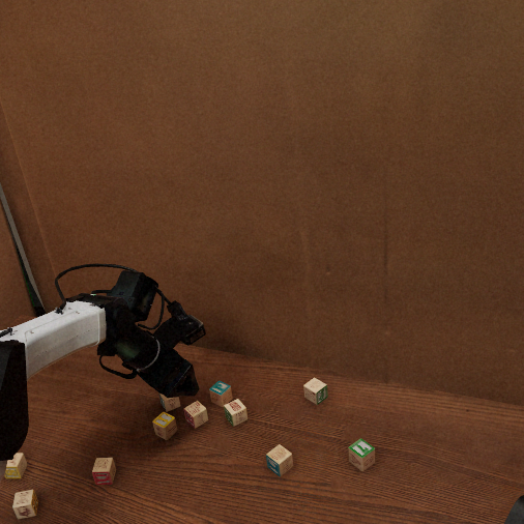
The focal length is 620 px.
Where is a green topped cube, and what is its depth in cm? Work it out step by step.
Location: (357, 453)
Edges: (350, 445), (373, 463)
Apparent size = √((373 - 350)² + (463 - 445)²) = 29 px
Physical size ≈ 4.6 cm
Depth = focal length · physical size / apparent size = 620 · 4.6 / 29 = 98.3 cm
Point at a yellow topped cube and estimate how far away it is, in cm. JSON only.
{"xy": [168, 425], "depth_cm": 107.4}
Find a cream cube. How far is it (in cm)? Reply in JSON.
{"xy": [193, 413], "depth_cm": 108.8}
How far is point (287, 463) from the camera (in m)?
0.975
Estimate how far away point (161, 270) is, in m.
1.283
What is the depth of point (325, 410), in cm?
108.7
